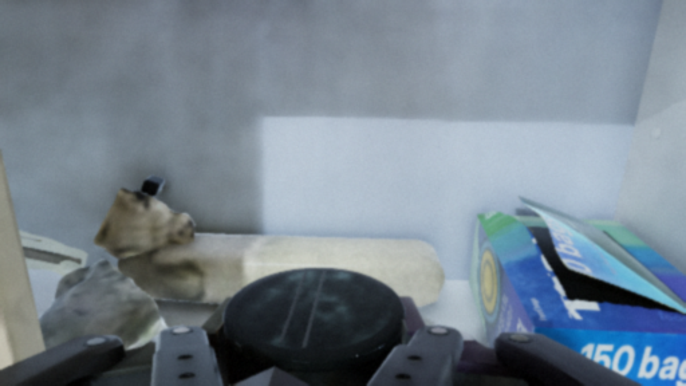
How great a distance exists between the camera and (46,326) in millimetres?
321

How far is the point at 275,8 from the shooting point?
410mm

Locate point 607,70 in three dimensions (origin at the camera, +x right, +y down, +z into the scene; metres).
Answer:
(0.237, -0.110, 0.423)

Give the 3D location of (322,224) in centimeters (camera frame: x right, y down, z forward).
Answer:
(-2.1, 3.2, 47.5)

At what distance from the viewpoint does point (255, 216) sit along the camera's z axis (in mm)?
473

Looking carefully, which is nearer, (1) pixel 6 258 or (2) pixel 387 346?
(2) pixel 387 346

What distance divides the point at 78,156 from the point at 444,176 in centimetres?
35.3

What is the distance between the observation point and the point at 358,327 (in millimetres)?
131

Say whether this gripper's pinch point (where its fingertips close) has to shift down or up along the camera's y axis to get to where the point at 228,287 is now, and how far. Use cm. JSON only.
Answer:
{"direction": "down", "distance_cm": 4.0}

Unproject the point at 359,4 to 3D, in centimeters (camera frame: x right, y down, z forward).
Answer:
(1.4, -16.2, 40.8)

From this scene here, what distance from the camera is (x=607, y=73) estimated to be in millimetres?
424

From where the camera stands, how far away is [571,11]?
407mm

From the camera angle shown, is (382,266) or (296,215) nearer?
(382,266)

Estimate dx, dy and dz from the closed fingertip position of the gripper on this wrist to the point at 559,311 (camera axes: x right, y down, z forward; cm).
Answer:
(14.5, 2.9, 13.1)

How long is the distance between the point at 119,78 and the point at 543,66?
38.3cm

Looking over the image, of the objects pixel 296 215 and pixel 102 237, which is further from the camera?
pixel 296 215

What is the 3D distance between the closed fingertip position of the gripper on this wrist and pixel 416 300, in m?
0.280

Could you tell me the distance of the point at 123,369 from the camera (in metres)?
0.110

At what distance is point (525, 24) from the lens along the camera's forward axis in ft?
1.349

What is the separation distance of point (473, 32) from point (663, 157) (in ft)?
0.627

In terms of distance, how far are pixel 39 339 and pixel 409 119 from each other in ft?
1.099

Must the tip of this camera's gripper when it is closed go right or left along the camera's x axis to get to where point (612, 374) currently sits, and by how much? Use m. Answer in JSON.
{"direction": "right", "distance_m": 0.061}

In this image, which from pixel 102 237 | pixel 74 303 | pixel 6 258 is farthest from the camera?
pixel 102 237

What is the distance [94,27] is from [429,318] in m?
0.394

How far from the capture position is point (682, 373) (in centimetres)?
28.9

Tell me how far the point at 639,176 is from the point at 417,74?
0.729ft

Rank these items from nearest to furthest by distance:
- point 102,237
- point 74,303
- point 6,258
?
point 6,258 < point 74,303 < point 102,237
